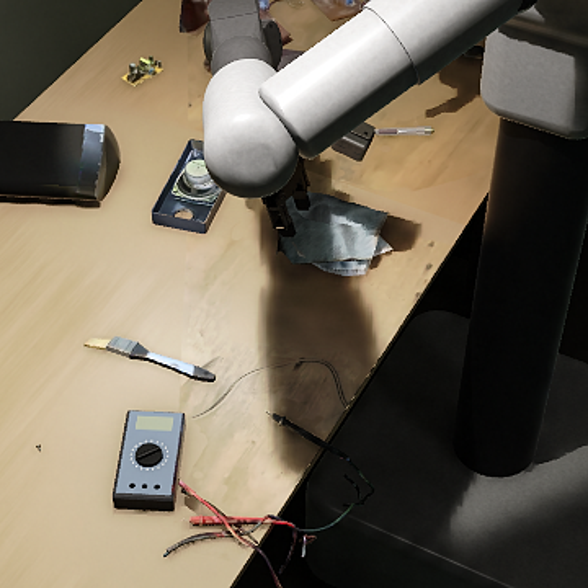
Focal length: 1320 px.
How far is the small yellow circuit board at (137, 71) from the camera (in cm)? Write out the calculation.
Real size ~ 6.7 cm
Edge pixels: (122, 79), (160, 60)
Apparent size = sqrt((160 - 122)**2 + (79 - 60)**2) = 42 px
Distance from the camera = focal length * real size / apparent size = 1320 * 6.7 / 42 = 210.6 cm
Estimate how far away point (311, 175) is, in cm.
184.4
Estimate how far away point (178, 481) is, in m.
1.49
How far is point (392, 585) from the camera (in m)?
2.03
